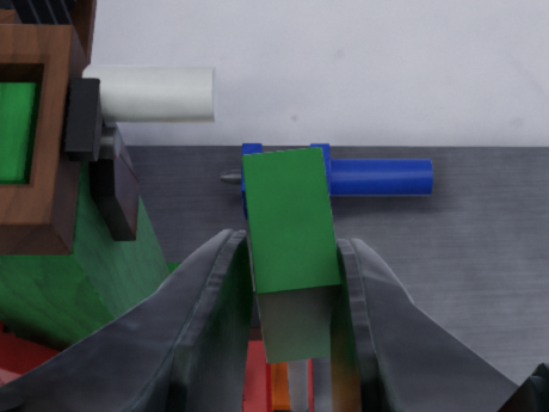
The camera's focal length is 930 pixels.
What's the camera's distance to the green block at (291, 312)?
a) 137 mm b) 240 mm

a

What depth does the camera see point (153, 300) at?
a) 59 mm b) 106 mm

b

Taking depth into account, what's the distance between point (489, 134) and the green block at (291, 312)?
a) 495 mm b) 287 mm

b

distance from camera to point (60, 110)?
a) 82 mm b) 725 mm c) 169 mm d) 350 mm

c

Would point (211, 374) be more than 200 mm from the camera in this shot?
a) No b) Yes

a

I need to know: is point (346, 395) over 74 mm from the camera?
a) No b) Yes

b

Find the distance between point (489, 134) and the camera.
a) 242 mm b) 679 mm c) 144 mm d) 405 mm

d

